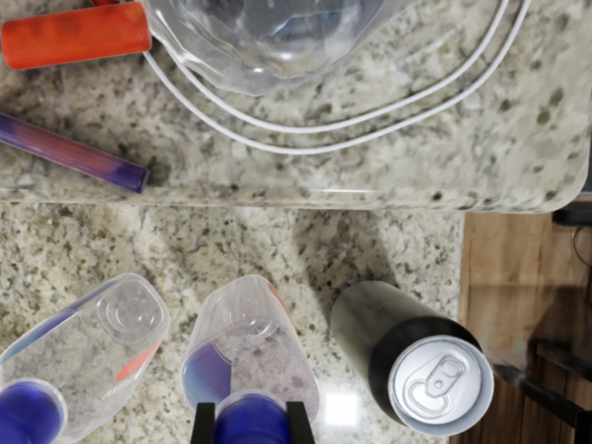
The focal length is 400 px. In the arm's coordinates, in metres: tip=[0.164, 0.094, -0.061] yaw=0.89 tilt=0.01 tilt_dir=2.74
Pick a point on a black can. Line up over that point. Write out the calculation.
Black can: at (422, 352)
Where the gripper would land: (250, 385)
Gap right in the image ≈ 0.091 m
Gap up in the image ≈ 0.012 m
Image right, in the arm's axes = (cos(yaw), sin(yaw)) = (cos(0.89), sin(0.89)) = (0.629, 0.777)
Image up, in the arm's axes = (-sin(yaw), cos(yaw)) = (-0.777, 0.629)
Move = gap right × image right + gap up × image up = 0.091 × (0.629, 0.777) + 0.012 × (-0.777, 0.629) = (0.048, 0.078) m
New position = tip + move = (0.164, 0.094) + (0.048, 0.078) = (0.212, 0.172) m
Length of the move = √(0.048² + 0.078²) = 0.092 m
Lined up already (within 0.02 m)? 0.092 ≥ 0.02, so no
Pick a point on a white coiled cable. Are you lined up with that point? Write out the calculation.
White coiled cable: at (480, 82)
Where the gripper would land: (250, 385)
Gap right in the image ≈ 0.112 m
Gap up in the image ≈ 0.150 m
Image right, in the arm's axes = (cos(yaw), sin(yaw)) = (cos(0.89), sin(0.89)) = (0.629, 0.777)
Image up, in the arm's axes = (-sin(yaw), cos(yaw)) = (-0.777, 0.629)
Move = gap right × image right + gap up × image up = 0.112 × (0.629, 0.777) + 0.150 × (-0.777, 0.629) = (-0.046, 0.181) m
New position = tip + move = (0.164, 0.094) + (-0.046, 0.181) = (0.118, 0.275) m
Length of the move = √((-0.046)² + 0.181²) = 0.187 m
Lined up (within 0.02 m)? 0.187 ≥ 0.02, so no
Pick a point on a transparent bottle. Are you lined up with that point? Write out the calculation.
Transparent bottle: at (249, 328)
Where the gripper would land: (250, 385)
Gap right in the image ≈ 0.000 m
Gap up in the image ≈ 0.032 m
Image right, in the arm's axes = (cos(yaw), sin(yaw)) = (cos(0.89), sin(0.89)) = (0.629, 0.777)
Image up, in the arm's axes = (-sin(yaw), cos(yaw)) = (-0.777, 0.629)
Move = gap right × image right + gap up × image up = 0.000 × (0.629, 0.777) + 0.032 × (-0.777, 0.629) = (-0.025, 0.020) m
New position = tip + move = (0.164, 0.094) + (-0.025, 0.020) = (0.139, 0.114) m
Length of the move = √((-0.025)² + 0.020²) = 0.032 m
Lined up (within 0.02 m)? 0.032 ≥ 0.02, so no
